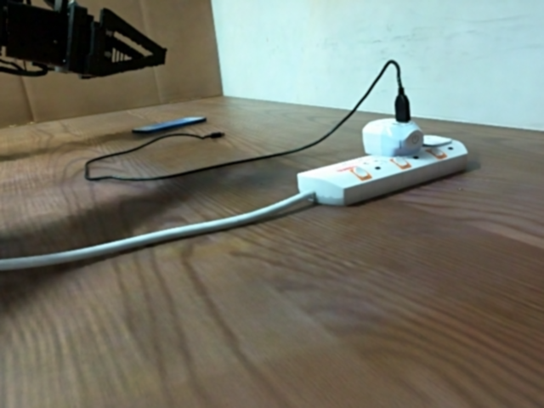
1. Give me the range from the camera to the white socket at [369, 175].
Roughly 19 inches.
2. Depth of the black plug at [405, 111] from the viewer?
Roughly 21 inches.
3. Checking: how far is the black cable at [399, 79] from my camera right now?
Roughly 21 inches.
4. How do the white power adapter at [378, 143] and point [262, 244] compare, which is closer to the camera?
Point [262, 244].
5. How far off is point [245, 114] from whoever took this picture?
Roughly 46 inches.
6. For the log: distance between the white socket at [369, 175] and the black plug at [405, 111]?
Roughly 4 inches.
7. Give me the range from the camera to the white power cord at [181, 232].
Roughly 17 inches.
